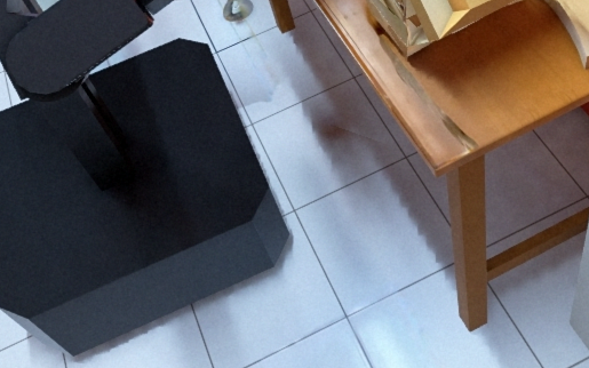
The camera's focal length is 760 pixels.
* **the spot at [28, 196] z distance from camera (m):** 1.7
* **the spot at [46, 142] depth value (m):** 1.8
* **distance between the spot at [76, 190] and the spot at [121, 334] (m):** 0.3
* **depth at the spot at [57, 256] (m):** 1.6
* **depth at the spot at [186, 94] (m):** 1.8
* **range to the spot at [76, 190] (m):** 1.7
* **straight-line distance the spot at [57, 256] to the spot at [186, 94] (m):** 0.5
